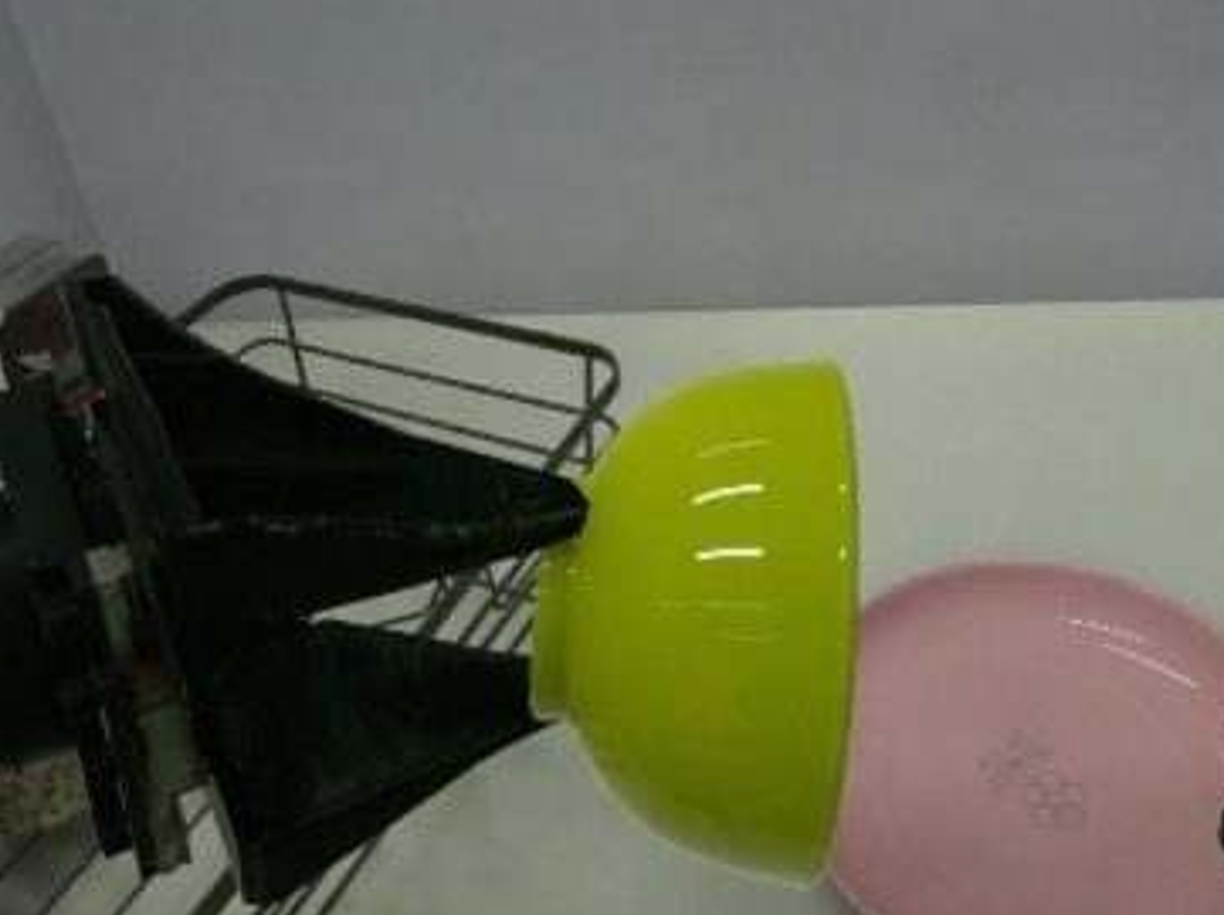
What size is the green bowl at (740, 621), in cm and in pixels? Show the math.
Physical size ~ 9.5 cm
Edges: (695, 380), (695, 860)
Apparent size = 860 - 380 = 480 px
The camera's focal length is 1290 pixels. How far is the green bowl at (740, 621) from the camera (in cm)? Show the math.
Distance from the camera = focal length * physical size / apparent size = 1290 * 9.5 / 480 = 25.5 cm
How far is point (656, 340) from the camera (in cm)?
81.1
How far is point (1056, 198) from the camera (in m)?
0.761
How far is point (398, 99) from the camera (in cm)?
78.6
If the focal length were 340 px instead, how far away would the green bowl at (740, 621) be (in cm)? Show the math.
Distance from the camera = focal length * physical size / apparent size = 340 * 9.5 / 480 = 6.7 cm
